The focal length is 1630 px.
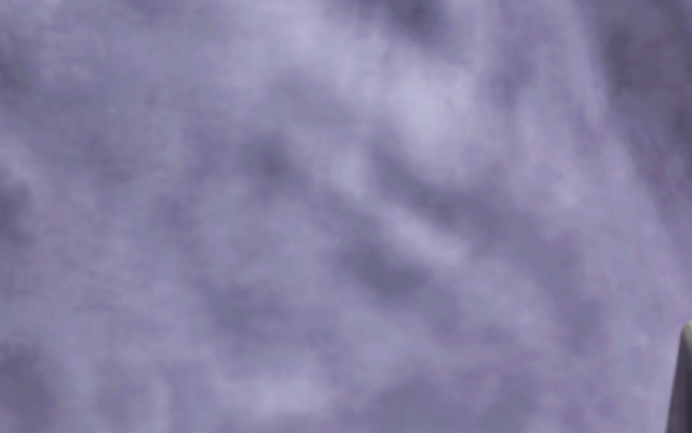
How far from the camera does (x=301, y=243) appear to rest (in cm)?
20.6

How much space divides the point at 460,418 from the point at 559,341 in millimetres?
16

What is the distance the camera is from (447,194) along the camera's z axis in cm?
20.8

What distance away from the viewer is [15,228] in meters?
0.21

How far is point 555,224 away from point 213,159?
0.148 ft

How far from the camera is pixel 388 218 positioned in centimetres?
20.6

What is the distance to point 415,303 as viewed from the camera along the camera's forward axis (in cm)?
20.7

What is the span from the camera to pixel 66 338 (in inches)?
8.13

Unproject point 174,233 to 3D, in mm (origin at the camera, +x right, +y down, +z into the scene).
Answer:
(-22, 2, 207)

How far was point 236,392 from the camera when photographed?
20.3cm

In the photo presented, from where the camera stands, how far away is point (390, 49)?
0.676 feet

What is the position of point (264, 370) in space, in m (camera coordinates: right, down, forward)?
(-0.010, 0.019, 0.203)

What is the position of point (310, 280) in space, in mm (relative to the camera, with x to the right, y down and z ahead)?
(-5, 8, 205)

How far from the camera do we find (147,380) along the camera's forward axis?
0.20 m
